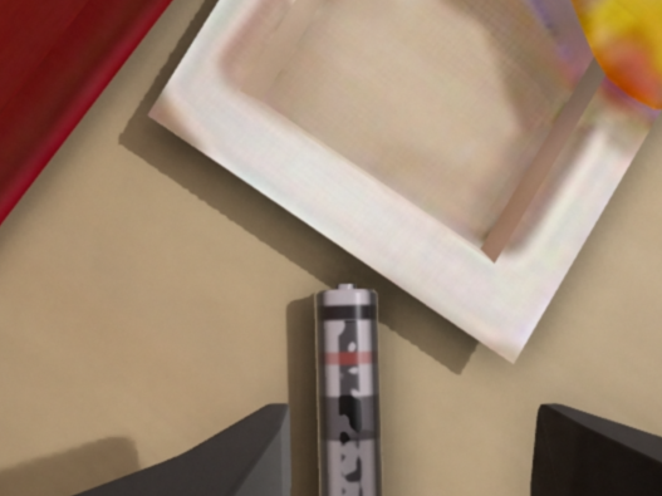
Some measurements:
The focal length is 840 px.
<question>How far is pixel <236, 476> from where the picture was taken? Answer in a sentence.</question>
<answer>Its depth is about 2.5 inches.</answer>
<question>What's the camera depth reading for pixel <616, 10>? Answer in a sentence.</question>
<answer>It's roughly 5.2 inches from the lens.</answer>
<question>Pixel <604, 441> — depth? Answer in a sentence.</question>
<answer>I'd estimate 3.2 inches.</answer>
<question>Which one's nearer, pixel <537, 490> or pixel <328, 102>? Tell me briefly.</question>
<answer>Pixel <537, 490>, it seems.</answer>
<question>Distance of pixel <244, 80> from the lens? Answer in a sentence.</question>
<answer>Pixel <244, 80> sits about 5.4 inches away.</answer>
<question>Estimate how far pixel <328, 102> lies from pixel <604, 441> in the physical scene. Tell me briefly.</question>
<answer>Best guess: 3.3 inches.</answer>
